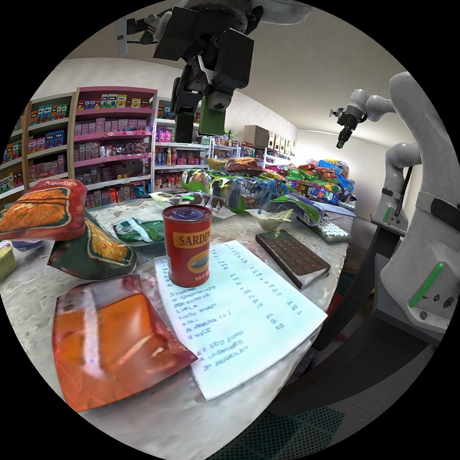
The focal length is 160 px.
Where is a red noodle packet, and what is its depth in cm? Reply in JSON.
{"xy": [49, 197], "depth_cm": 10.7}
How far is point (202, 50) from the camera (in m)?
0.095
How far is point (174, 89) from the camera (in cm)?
15.8
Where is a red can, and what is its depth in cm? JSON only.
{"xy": [190, 231], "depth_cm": 15.3}
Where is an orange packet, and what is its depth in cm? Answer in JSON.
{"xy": [139, 350], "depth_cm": 9.0}
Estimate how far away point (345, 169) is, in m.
1.242
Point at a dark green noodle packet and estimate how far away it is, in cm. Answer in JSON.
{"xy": [109, 252], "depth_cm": 16.5}
